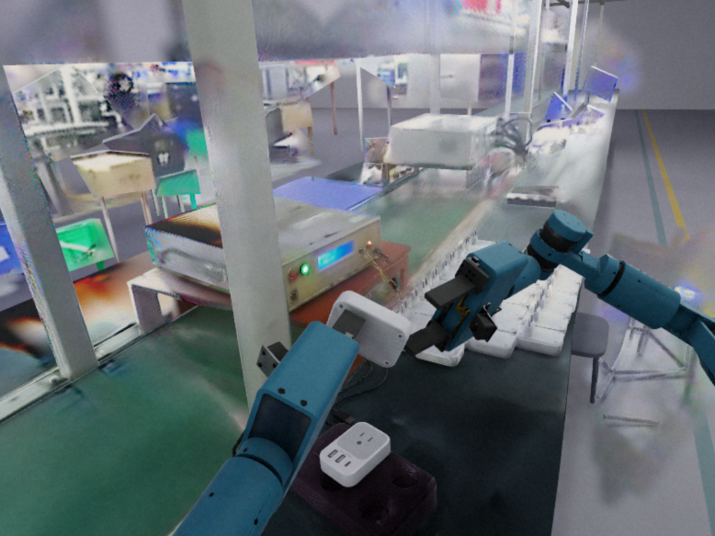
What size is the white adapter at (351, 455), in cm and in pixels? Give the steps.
True size ≈ 8.7 cm
Endpoints: (329, 476), (379, 430)
Size in pixels = √((379 − 329)² + (476 − 430)²) = 68 px
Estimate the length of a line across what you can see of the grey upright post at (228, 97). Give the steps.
True size ≈ 7.1 cm
Endpoints: (199, 103), (262, 92)
Size in pixels = √((262 − 199)² + (103 − 92)²) = 64 px
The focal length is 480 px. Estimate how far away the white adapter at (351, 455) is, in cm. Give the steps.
Depth = focal length × true size ÷ size in pixels = 480 × 8.7 ÷ 68 = 61.4 cm
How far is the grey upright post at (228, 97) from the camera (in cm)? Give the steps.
Depth = focal length × true size ÷ size in pixels = 480 × 7.1 ÷ 64 = 53.2 cm
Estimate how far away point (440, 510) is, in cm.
59.9
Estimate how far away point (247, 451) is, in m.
0.342
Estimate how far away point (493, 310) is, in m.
0.657
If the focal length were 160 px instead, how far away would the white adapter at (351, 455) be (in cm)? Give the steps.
Depth = focal length × true size ÷ size in pixels = 160 × 8.7 ÷ 68 = 20.5 cm
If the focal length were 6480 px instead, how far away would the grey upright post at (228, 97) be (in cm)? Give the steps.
Depth = focal length × true size ÷ size in pixels = 6480 × 7.1 ÷ 64 = 718.9 cm
